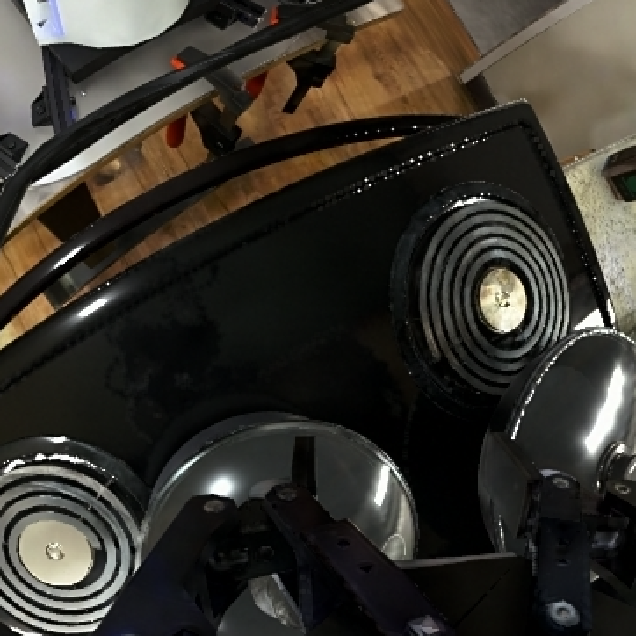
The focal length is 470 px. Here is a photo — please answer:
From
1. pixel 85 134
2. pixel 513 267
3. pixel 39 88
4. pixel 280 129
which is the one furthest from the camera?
pixel 280 129

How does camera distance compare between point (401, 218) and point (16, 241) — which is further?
point (16, 241)

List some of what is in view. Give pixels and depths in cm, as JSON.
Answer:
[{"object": "black oven door handle", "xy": [67, 262], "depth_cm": 36.5}]

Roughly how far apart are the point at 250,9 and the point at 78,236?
0.293m

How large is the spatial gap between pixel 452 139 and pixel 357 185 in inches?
4.54

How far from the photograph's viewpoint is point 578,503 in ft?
0.332

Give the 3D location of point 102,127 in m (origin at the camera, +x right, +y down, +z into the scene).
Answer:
(-0.056, -0.052, 0.109)

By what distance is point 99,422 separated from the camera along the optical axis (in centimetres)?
31.2

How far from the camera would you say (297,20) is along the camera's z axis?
0.354ft

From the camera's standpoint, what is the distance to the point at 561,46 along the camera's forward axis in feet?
3.721

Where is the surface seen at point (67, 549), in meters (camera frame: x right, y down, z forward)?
(-0.191, 0.168, 0.288)

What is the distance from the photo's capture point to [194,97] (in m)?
0.426

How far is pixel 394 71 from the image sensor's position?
1463 millimetres

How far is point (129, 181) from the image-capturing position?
3.865 ft

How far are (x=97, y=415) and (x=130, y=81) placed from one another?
0.323 metres

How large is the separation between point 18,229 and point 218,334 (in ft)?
0.785

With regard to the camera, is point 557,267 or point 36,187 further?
point 557,267

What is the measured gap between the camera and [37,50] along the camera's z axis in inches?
14.62
